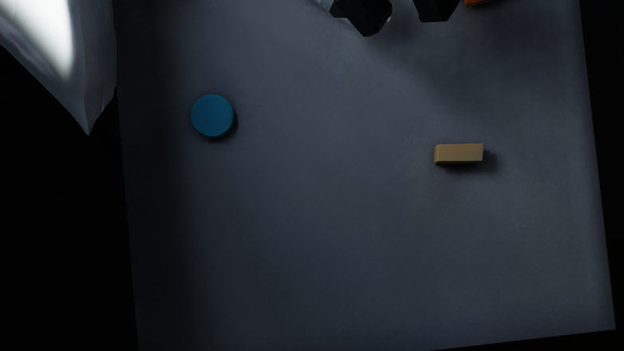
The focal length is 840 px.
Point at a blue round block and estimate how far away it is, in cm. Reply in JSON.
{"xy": [213, 111], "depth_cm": 107.3}
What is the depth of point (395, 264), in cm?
108.7
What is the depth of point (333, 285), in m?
1.084
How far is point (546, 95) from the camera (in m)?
1.101
